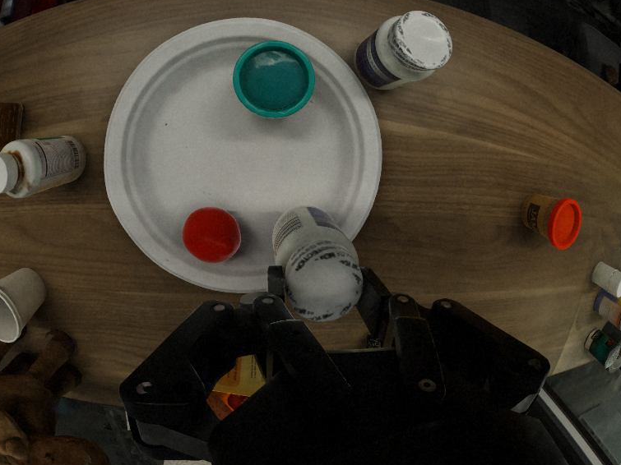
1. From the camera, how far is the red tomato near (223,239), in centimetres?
22.0 centimeters
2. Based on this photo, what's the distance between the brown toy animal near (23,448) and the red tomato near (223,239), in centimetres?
23.7 centimeters
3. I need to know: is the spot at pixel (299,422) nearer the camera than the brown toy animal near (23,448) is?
Yes
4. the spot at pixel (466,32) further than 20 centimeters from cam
Yes
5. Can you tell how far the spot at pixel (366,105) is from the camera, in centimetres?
23.2 centimeters
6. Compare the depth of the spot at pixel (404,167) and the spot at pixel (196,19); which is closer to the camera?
The spot at pixel (196,19)
